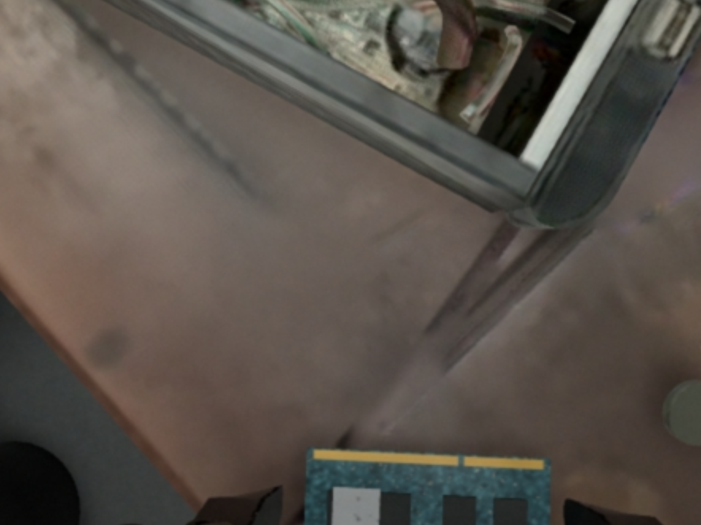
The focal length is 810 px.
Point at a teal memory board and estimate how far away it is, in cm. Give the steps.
Position in the image: (386, 497)
Endpoints: (304, 502), (550, 514)
Apparent size = sqrt((550 - 304)^2 + (514 - 502)^2) = 246 px
True size ≈ 6.8 cm
Distance from the camera = focal length * true size / apparent size = 810 * 6.8 / 246 = 22.4 cm
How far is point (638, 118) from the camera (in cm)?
17.6
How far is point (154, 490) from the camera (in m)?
0.77
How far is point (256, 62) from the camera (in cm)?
18.8
